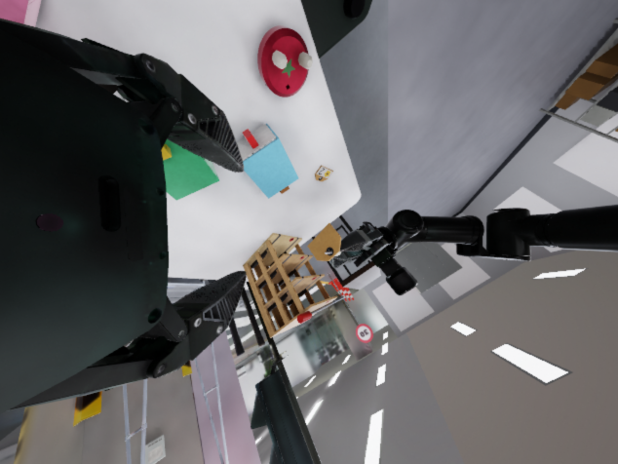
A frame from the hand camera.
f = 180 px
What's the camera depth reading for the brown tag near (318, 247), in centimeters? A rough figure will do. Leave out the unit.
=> 28
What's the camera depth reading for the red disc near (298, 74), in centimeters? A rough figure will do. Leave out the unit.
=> 26
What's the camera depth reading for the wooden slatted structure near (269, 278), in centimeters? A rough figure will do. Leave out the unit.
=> 57
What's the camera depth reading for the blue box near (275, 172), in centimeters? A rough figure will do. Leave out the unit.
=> 34
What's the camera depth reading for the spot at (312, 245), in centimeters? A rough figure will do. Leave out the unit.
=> 28
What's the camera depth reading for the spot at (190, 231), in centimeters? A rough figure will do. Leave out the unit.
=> 42
